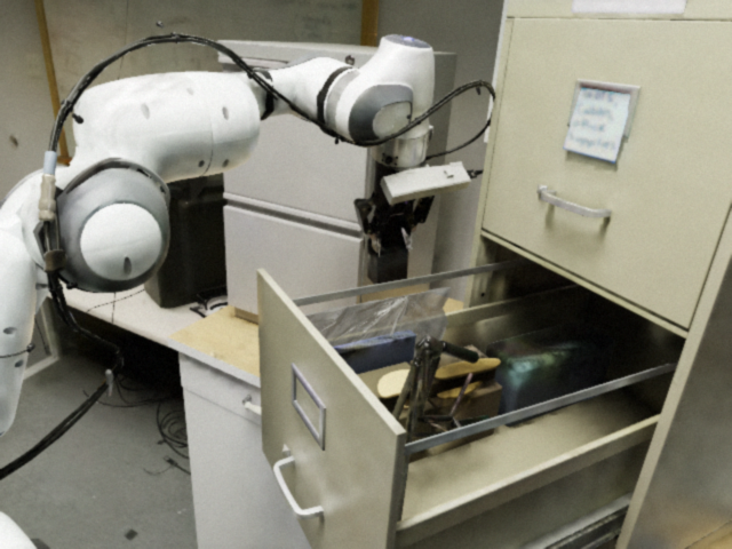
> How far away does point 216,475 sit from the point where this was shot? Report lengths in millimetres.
1480 millimeters.
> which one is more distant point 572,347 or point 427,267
Point 427,267.
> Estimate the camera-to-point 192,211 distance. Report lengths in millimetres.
1770 millimeters.
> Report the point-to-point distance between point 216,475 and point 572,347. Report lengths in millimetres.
1037 millimeters.
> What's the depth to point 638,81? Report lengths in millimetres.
598 millimeters.
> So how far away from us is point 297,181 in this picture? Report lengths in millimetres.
1188 millimeters.
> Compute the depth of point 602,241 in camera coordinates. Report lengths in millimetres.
670 millimeters.
